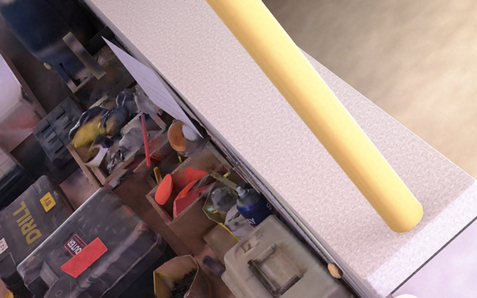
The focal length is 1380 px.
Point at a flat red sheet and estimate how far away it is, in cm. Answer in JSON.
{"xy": [88, 255], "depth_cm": 320.3}
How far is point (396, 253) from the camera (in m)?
1.518
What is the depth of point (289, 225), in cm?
301.8
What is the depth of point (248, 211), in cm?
294.9
